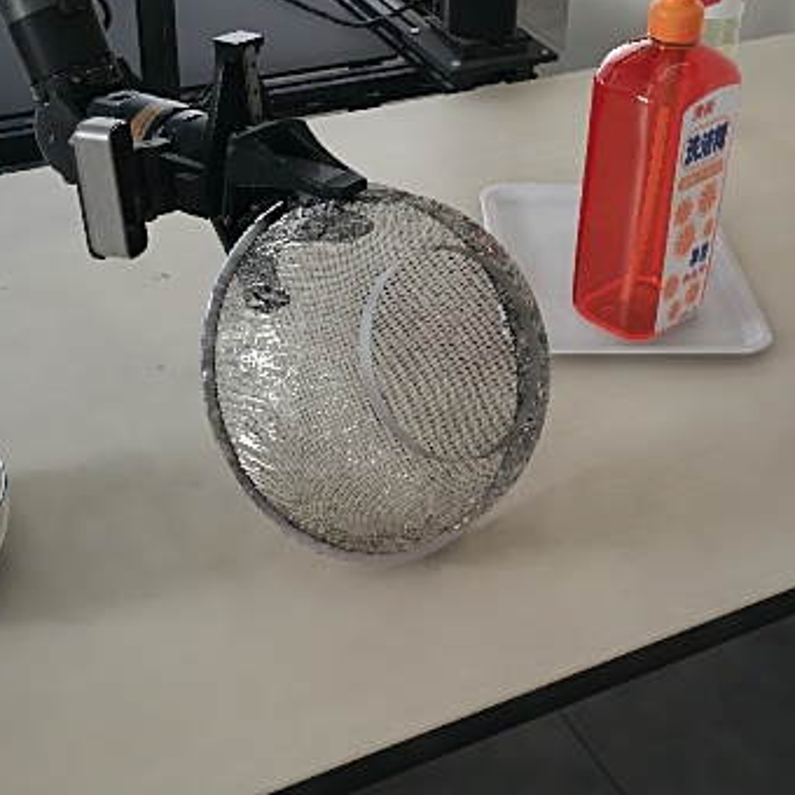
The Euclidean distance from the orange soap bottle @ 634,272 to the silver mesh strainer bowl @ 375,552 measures 29.6 cm.
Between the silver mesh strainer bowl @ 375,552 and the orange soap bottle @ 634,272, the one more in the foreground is the silver mesh strainer bowl.
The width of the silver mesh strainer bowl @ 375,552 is 20.0 cm.
